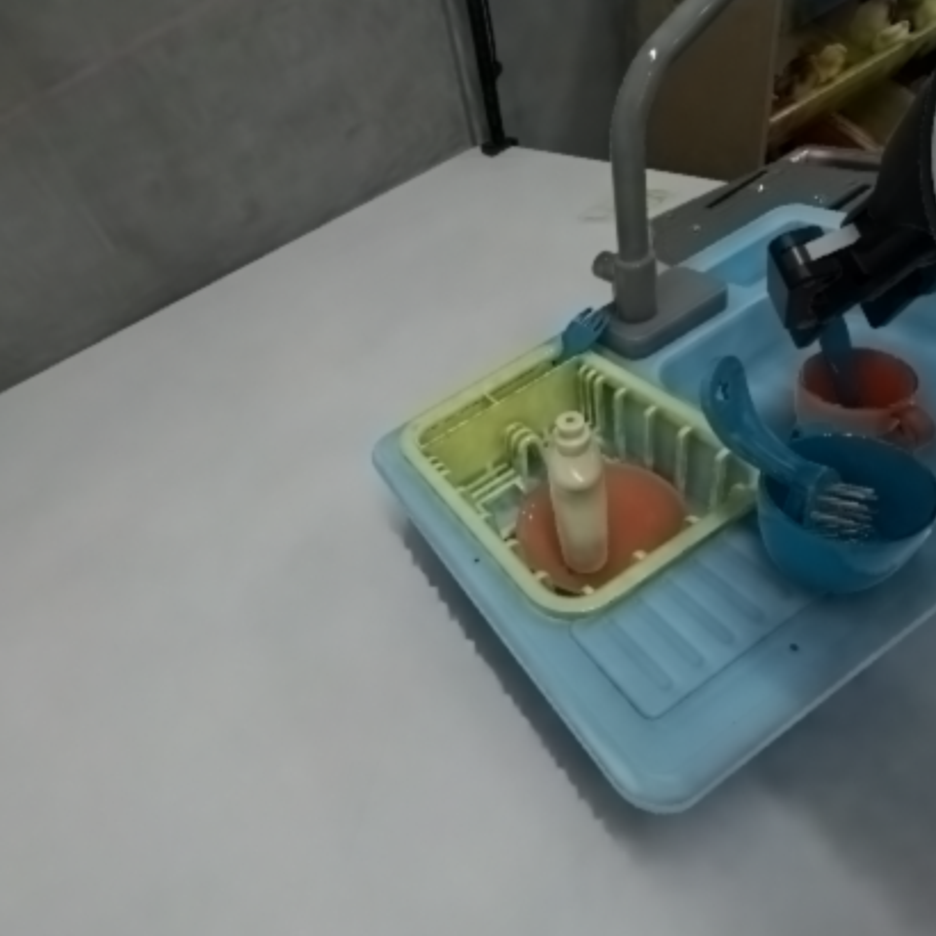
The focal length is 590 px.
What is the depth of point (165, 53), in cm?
78.0
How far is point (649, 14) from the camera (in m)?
1.036
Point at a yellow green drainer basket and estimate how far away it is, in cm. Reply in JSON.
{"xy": [489, 432], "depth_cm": 37.9}
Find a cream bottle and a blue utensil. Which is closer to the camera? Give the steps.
Cream bottle: at (581, 503), depth ≈ 29.6 cm
Blue utensil: at (743, 437), depth ≈ 24.0 cm
Comparison: 24.0 < 29.6
Answer: blue utensil
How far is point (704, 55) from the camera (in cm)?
99.7
